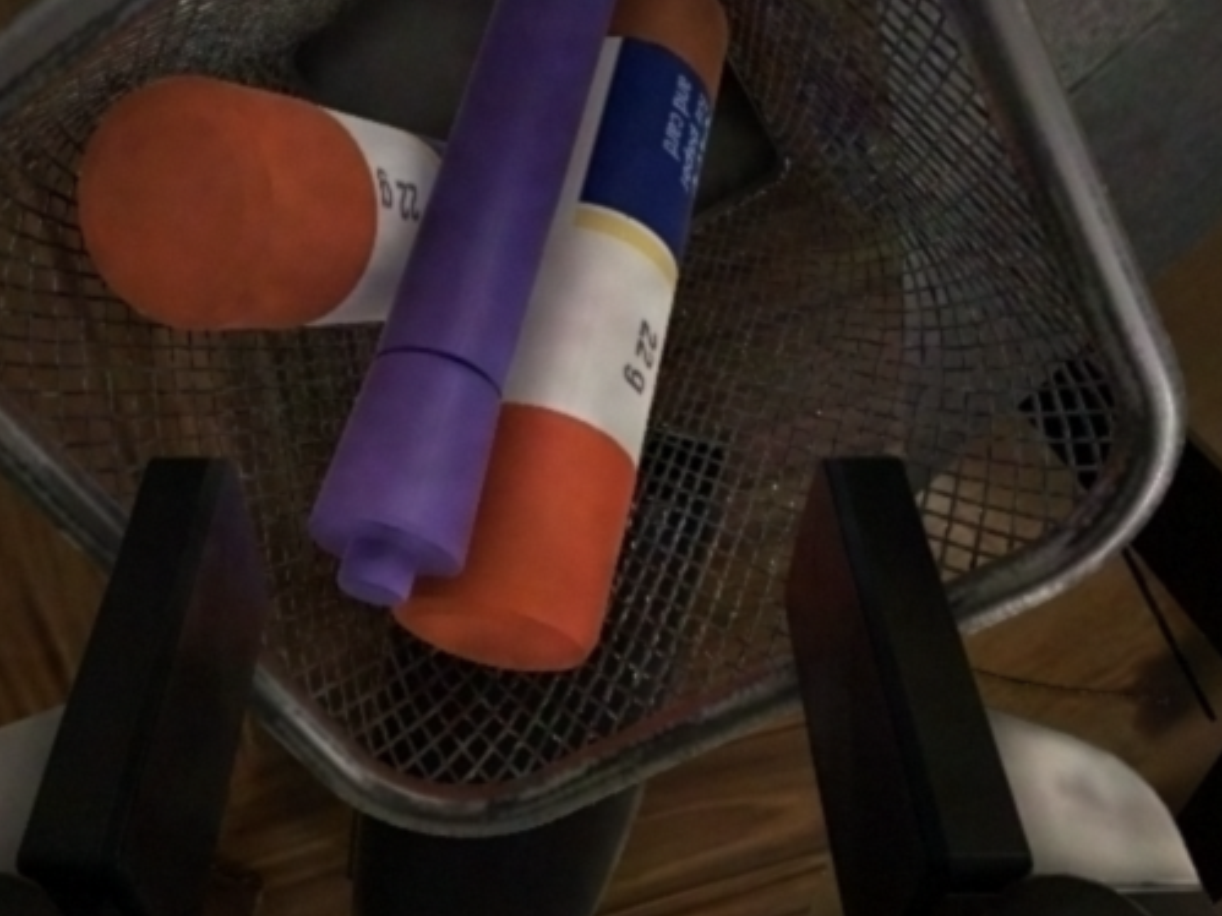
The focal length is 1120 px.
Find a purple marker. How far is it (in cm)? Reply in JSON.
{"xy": [390, 459], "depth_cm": 11.9}
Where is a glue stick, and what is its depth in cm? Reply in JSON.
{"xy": [246, 197], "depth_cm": 11.1}
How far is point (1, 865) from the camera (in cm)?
7.4
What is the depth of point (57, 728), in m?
0.081
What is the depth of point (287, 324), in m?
0.130
